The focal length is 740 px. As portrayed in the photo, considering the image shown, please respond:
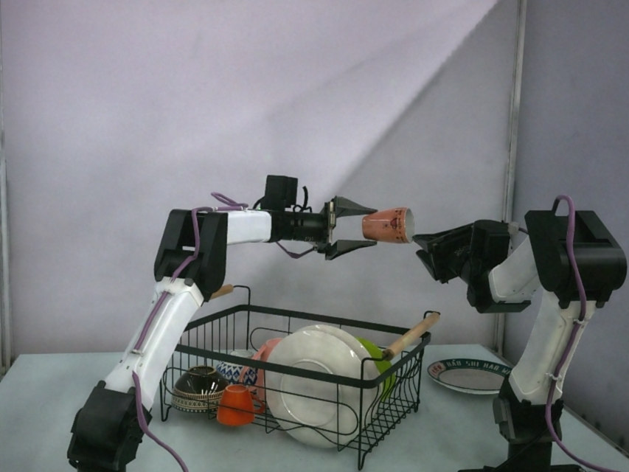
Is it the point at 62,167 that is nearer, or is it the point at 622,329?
the point at 622,329

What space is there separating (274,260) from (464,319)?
0.518 metres

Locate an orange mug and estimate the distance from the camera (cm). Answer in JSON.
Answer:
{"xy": [234, 399], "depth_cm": 126.4}

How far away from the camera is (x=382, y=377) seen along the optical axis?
1160 mm

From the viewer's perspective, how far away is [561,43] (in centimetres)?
162.0

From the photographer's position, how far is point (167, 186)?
171.8 cm

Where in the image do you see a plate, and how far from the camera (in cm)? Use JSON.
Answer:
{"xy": [479, 372], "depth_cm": 163.6}

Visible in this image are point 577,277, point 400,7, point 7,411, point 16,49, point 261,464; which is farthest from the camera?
point 400,7

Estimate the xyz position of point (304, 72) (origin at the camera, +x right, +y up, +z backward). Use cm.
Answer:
(-2.2, 38.0, -173.3)

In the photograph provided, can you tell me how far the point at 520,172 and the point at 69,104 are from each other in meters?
1.064

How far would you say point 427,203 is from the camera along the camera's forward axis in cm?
183.8

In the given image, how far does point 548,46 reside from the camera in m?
1.678

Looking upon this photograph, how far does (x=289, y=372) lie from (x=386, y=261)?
70.8 centimetres

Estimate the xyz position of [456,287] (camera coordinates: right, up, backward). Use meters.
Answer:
(0.362, -0.130, -1.886)

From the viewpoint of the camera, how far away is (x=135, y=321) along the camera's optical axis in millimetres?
1757

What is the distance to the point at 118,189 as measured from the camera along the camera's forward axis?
1.700m

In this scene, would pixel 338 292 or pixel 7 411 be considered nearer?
pixel 7 411

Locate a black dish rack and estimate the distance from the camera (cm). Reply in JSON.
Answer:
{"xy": [402, 341], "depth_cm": 118.3}

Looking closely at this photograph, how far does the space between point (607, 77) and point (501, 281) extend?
0.574 metres

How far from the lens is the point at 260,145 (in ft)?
5.713
